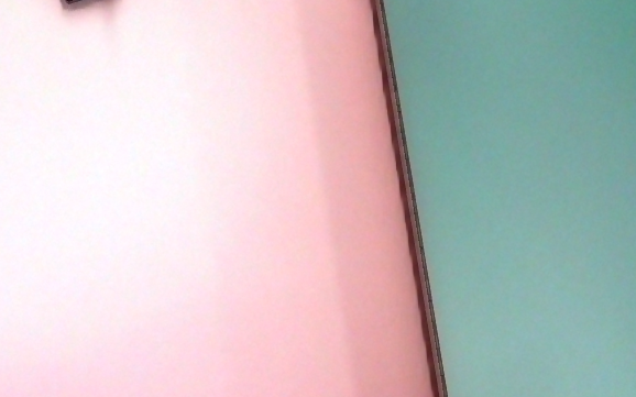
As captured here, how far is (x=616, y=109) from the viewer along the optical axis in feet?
3.285

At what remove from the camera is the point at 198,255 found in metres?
1.014

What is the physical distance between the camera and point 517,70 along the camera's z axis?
1.008m

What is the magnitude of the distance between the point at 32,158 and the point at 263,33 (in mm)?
66

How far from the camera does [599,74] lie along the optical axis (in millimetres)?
1006

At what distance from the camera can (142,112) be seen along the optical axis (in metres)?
1.034

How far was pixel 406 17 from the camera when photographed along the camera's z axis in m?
1.016

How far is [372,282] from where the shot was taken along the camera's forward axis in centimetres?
100.8

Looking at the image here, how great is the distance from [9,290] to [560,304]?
136mm

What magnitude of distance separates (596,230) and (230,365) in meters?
0.094

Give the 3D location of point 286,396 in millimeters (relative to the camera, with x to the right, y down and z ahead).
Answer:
(-7, 47, 994)

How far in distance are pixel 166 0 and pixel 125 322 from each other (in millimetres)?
91

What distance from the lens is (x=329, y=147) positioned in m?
1.027

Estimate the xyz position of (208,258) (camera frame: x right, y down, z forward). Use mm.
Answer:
(-27, 15, 1013)

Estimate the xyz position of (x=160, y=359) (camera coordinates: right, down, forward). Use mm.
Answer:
(-38, 38, 1000)

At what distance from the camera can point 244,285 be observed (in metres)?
1.009
